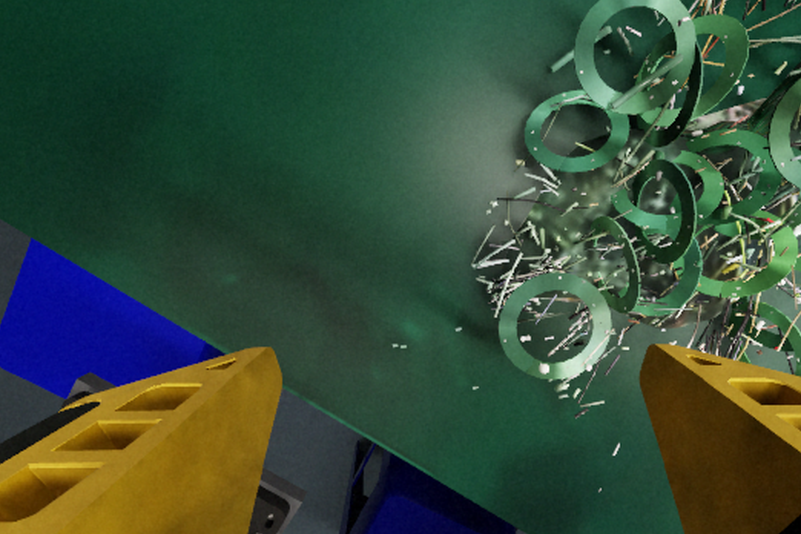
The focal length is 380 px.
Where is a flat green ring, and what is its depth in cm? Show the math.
Position in the image: (508, 333)
Opposite edges: (521, 370), (587, 282)
Apparent size = sqrt((587 - 521)^2 + (370 - 282)^2) = 110 px
Actual size ≈ 6.6 cm
Distance = focal length * actual size / apparent size = 380 * 6.6 / 110 = 22.8 cm
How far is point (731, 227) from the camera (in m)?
0.263
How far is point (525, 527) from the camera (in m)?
0.336
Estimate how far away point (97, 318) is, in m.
0.565
